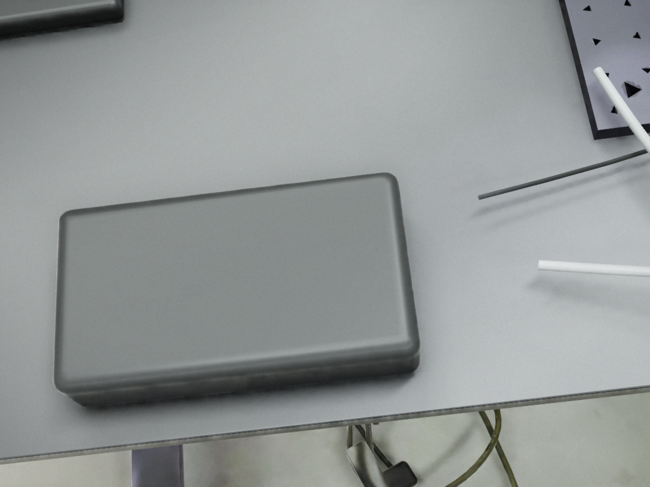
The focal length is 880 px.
What distance separates the spot at (x=321, y=219) from the camera? Tell me briefly. Answer: 49.1 centimeters.
the spot at (x=330, y=429) vs the gray box near (x=244, y=280), which is further away
Tell me briefly. Answer: the spot at (x=330, y=429)
between the spot at (x=207, y=133) and the spot at (x=57, y=267) which is further from camera
Tell me briefly. Answer: I'd go with the spot at (x=207, y=133).
How far does the spot at (x=462, y=467) lie from the point of view of this shot? Tell me briefly. Answer: Its depth is about 129.4 centimeters.
